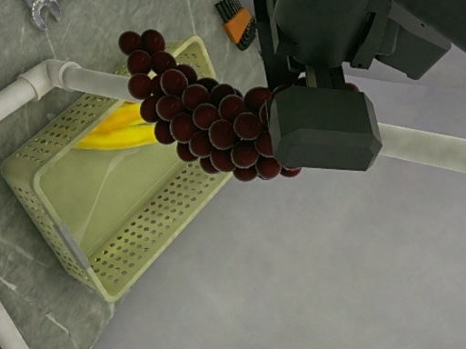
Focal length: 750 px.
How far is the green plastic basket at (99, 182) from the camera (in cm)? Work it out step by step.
Physical size ≈ 21.6 cm
Opposite edges: (46, 126), (171, 241)
Size in the image = √((171 - 46)² + (241 - 126)²) = 170 px
Distance from the camera = focal length × physical size / size in the image = 750 × 21.6 / 170 = 95.3 cm
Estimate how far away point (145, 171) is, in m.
1.03
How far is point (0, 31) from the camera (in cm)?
81.5
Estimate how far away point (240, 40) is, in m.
1.13
